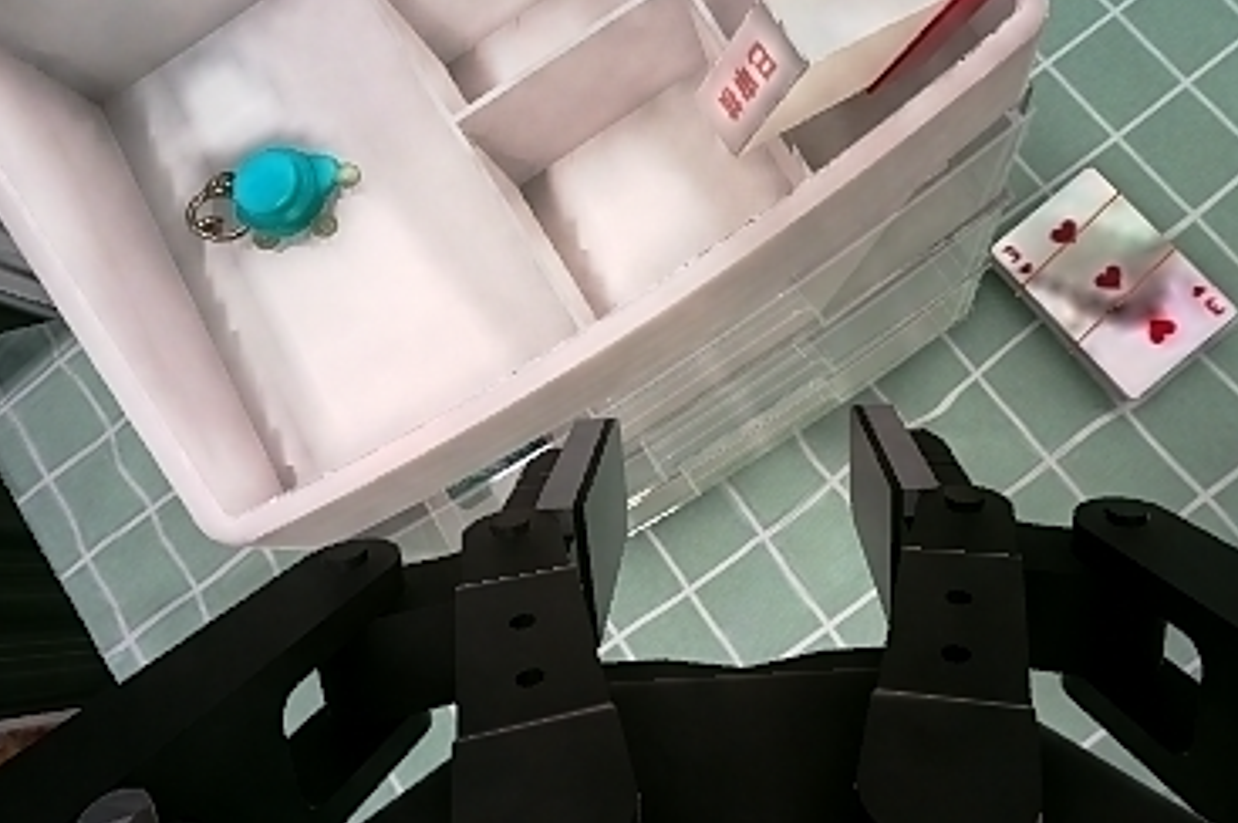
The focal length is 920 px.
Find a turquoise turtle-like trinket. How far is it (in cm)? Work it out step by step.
Pixel: (288, 177)
Endpoints: (273, 148), (273, 246)
Span in the image = 246 - 148 = 98 px
Physical span: about 2.4 cm
Distance from the camera = focal length * physical span / span in the image = 920 * 2.4 / 98 = 22.5 cm
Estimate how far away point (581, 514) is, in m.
0.12
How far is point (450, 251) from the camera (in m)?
0.23
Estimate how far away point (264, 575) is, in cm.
41.8
